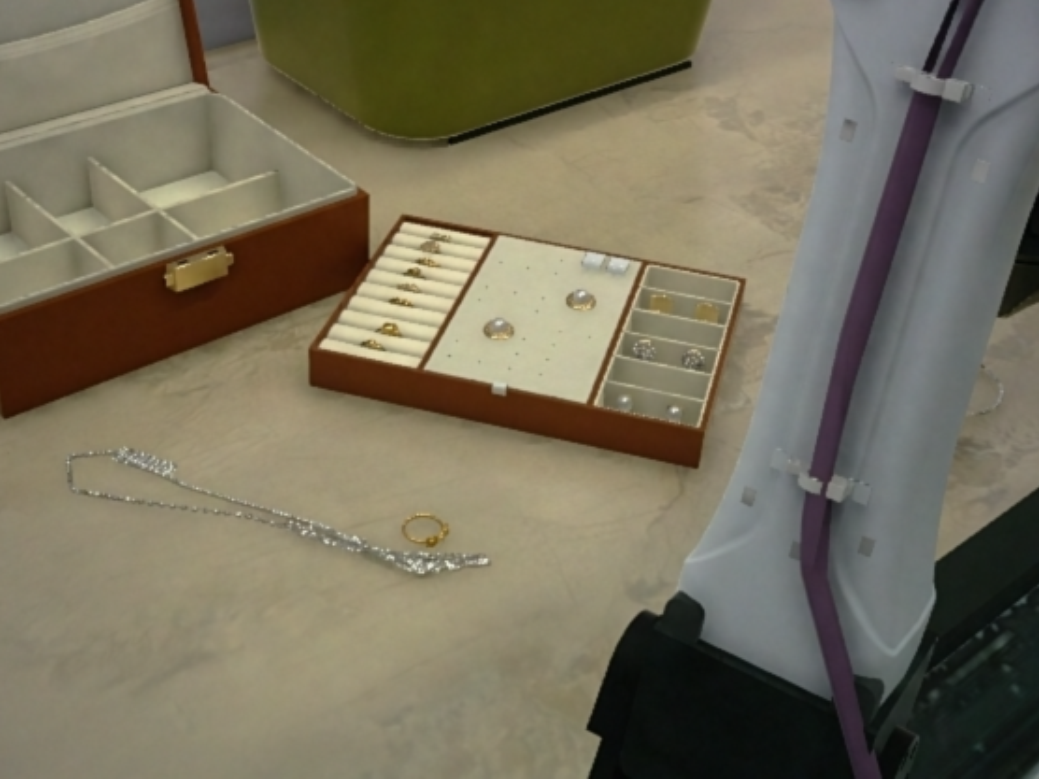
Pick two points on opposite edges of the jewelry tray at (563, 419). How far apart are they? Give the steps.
Real span ≈ 21.2 cm
Edges: (345, 293), (725, 374)
Span in the image = √((725 - 345)² + (374 - 293)²) = 389 px
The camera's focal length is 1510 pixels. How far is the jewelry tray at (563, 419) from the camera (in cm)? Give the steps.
Distance from the camera = focal length · real span / span in the image = 1510 · 21.2 / 389 = 82.3 cm
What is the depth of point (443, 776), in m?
0.589
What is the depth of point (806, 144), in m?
1.068
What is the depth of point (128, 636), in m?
0.642
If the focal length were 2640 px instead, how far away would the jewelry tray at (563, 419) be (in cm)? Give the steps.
Distance from the camera = focal length · real span / span in the image = 2640 · 21.2 / 389 = 143.9 cm
